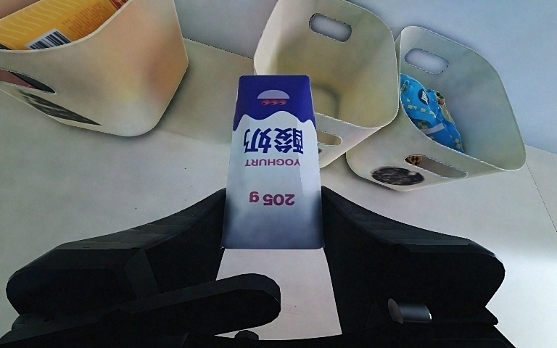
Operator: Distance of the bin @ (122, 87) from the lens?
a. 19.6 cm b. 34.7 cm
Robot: a
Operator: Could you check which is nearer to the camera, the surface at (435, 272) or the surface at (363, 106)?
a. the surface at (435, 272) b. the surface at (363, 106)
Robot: a
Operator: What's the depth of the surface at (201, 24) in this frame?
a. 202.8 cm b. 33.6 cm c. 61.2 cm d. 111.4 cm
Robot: b
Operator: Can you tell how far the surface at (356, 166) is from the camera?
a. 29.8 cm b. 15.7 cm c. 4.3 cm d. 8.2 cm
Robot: a
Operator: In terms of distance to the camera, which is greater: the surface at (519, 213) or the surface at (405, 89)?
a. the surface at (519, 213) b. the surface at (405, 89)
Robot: a
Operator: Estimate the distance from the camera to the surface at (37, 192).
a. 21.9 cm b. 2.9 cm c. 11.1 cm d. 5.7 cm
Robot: a
